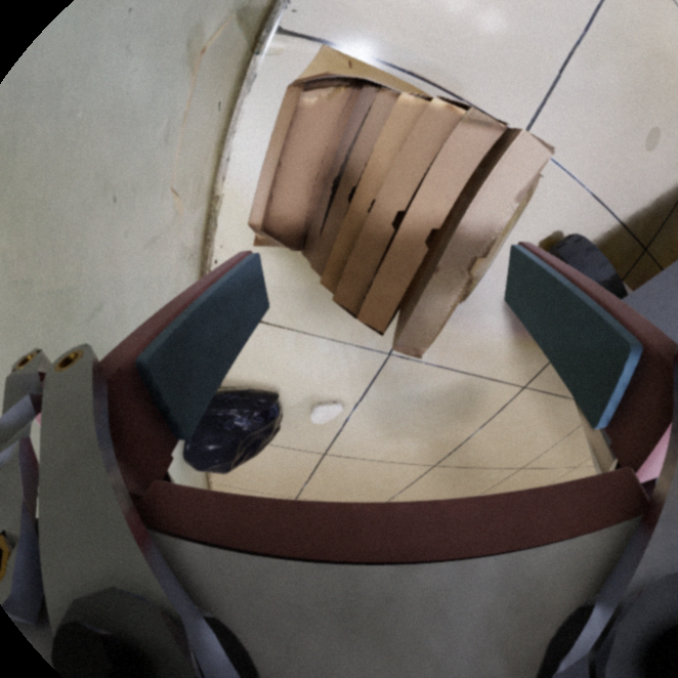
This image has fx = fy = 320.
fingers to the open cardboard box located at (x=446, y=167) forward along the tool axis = 9.7cm
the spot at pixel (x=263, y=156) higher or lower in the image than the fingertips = higher
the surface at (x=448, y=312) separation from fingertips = 11.5cm
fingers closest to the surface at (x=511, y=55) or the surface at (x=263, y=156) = the surface at (x=263, y=156)
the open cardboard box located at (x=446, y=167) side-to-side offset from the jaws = right: 3.8cm
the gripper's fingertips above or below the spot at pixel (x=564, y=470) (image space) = above
